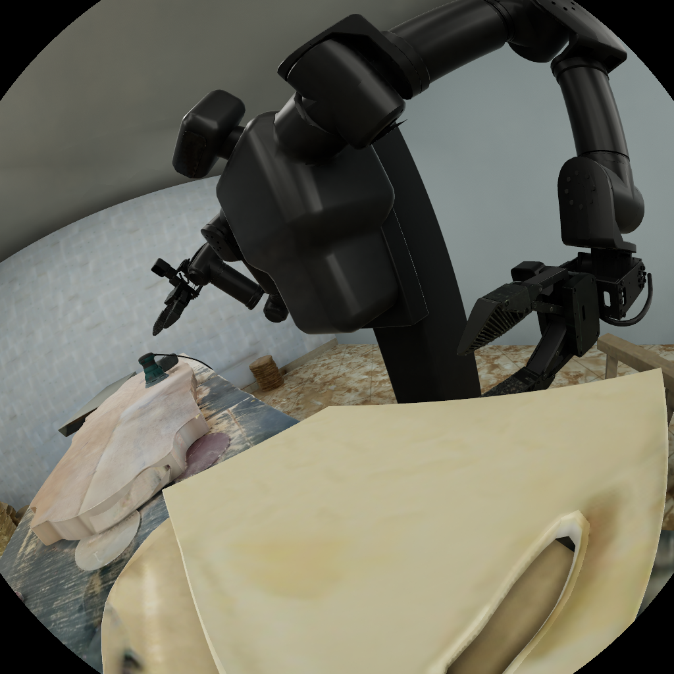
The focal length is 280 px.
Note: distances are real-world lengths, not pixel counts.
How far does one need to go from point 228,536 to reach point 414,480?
0.13 metres

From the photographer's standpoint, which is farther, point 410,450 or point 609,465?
point 410,450

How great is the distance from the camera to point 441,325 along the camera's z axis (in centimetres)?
55.6

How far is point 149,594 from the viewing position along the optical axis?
116mm

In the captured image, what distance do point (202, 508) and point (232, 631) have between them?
12.2 cm

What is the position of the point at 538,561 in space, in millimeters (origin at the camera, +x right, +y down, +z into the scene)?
(100, 111, 83)

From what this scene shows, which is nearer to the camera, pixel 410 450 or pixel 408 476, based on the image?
pixel 408 476

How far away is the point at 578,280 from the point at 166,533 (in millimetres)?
448

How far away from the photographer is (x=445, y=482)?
14.3 cm

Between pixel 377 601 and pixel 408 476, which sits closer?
pixel 377 601

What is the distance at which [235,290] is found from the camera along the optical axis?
785mm

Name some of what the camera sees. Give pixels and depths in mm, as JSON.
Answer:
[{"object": "whitish sanding disc", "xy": [122, 537], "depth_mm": 206}, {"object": "large wooden slab", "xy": [127, 457], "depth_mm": 345}, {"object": "teal orbital hand sander", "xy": [151, 372], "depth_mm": 980}, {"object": "purple sanding disc", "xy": [204, 450], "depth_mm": 382}, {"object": "pale board", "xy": [478, 497], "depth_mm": 121}]

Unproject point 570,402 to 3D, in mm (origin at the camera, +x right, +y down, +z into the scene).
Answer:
(164, 46, 148)

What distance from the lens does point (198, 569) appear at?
4.78 inches

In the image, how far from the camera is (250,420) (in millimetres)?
444

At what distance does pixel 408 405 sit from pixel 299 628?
0.638 feet

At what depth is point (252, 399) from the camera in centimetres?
54.4

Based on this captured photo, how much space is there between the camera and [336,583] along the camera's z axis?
101mm
